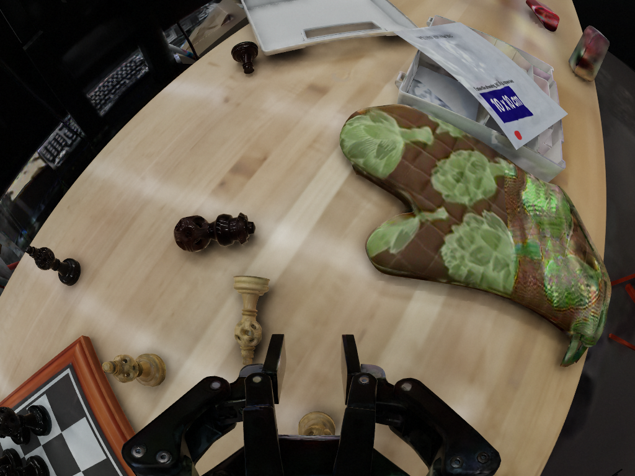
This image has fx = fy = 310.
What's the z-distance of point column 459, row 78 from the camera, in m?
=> roughly 0.273 m
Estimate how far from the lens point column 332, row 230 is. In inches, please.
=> roughly 10.8 in
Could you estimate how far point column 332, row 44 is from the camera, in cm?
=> roughly 38.7 cm
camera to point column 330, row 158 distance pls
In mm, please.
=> roughly 304 mm
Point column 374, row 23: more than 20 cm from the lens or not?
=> yes
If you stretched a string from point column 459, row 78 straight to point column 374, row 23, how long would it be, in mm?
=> roughly 185 mm
